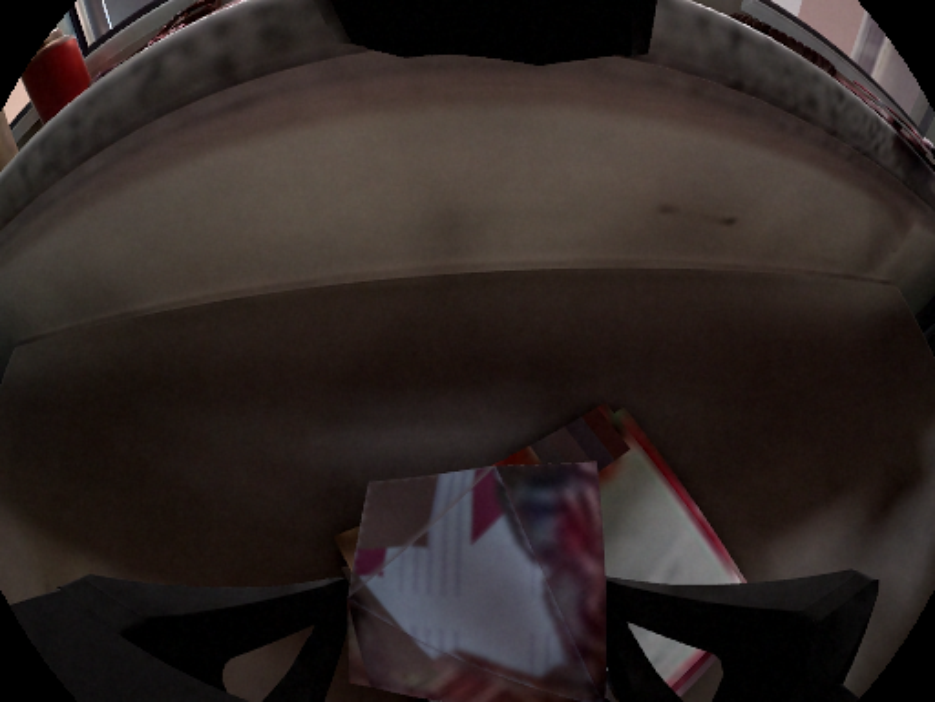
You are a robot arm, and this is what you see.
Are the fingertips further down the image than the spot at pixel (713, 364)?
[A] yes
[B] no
A
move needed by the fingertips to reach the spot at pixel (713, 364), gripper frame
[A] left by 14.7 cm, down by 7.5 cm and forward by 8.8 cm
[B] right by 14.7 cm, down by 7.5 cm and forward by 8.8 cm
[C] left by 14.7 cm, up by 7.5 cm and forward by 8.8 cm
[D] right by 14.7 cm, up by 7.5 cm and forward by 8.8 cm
D
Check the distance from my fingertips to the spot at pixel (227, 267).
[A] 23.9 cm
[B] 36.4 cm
A
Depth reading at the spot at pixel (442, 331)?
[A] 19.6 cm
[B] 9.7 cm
A
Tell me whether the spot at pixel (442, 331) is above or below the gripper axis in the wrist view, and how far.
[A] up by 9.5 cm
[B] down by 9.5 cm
A
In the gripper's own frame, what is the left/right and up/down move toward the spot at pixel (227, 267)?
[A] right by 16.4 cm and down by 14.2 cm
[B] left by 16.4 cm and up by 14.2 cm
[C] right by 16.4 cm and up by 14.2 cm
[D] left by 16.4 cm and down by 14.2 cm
B
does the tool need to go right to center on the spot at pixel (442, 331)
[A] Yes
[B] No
B
